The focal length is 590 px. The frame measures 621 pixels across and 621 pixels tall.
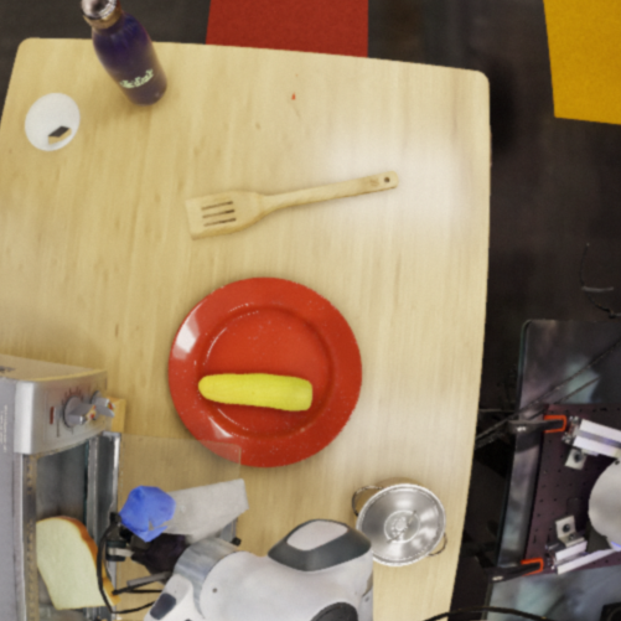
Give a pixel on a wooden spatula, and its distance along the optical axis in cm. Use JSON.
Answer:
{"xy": [253, 208], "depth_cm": 79.2}

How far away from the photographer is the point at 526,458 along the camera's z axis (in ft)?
2.99

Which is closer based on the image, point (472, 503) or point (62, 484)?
point (62, 484)

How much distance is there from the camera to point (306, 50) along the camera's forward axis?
5.356 ft

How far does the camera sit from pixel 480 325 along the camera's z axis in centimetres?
81.4

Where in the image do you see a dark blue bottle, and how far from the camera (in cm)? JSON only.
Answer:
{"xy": [134, 50], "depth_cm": 62.5}

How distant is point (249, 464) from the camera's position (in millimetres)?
775

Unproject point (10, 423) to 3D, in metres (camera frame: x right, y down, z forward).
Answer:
(-0.301, 0.127, 0.543)

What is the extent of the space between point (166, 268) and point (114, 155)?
18.3cm

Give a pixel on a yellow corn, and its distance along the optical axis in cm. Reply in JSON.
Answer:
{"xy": [248, 394], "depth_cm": 75.8}

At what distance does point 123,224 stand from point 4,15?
140.0cm

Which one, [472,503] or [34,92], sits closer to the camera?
[34,92]

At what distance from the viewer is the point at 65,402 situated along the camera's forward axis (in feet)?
1.97

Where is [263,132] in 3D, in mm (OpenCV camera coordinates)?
(-67, -252, 801)

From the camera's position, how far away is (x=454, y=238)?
813mm

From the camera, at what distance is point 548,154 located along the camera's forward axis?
5.434 feet

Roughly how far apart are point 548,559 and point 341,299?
1.912 ft

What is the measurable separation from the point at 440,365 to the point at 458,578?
115.5 centimetres

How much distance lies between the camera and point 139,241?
0.79 m

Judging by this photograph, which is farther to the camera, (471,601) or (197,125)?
(471,601)
